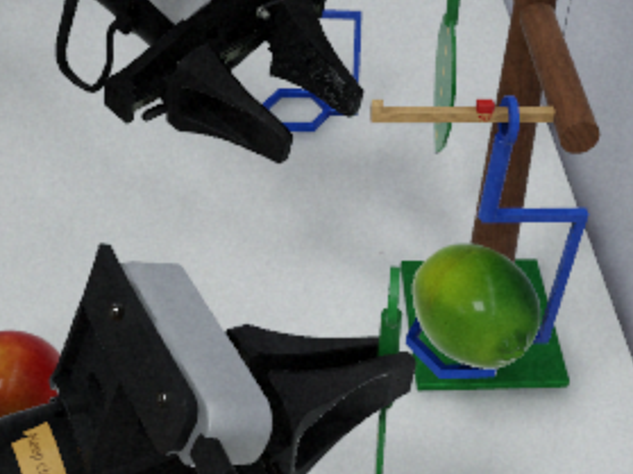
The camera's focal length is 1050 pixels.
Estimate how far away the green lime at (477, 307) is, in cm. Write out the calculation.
True size: about 7.9 cm
Opposite edges: (428, 258), (523, 353)
Apparent size = sqrt((523 - 428)^2 + (353 - 258)^2) = 134 px
Distance = focal length * true size / apparent size = 1050 * 7.9 / 134 = 61.9 cm
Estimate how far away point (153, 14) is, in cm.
61.0
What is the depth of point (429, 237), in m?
0.861
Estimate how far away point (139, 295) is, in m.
0.349
